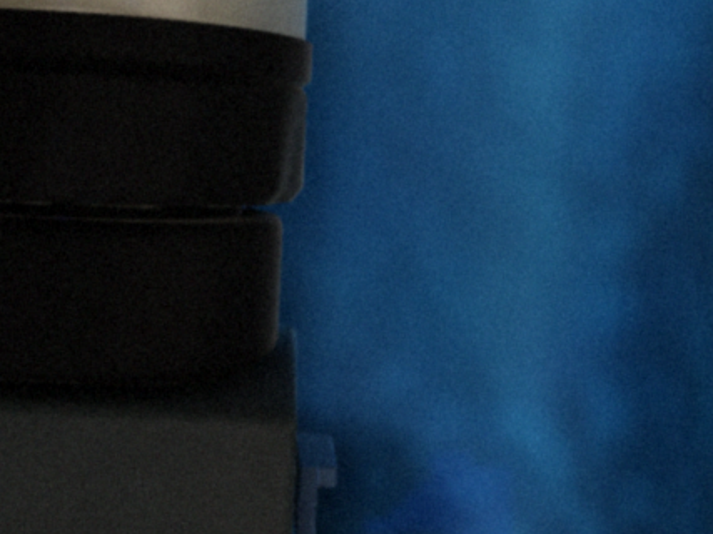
Prompt: What's the distance to the spot at pixel (394,211) from the camera position (centimeters)? Roughly is fine. Return JSON.
Response: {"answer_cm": 10}

Prompt: What's the distance to the spot at pixel (461,259) from the camera position (centimeters)? Roughly is fine. Return JSON.
Response: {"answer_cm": 10}

Prompt: What's the distance to the spot at pixel (179,331) from the camera position (centimeters)? Roughly is fine. Return JSON.
Response: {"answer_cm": 7}

Prompt: What's the distance to the spot at pixel (702,533) from the camera position (centimeters)? Roughly is fine. Return JSON.
Response: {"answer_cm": 10}

Prompt: What's the distance to the spot at pixel (520,413) from the camera position (centimeters)? Roughly is fine. Return JSON.
Response: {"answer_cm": 10}

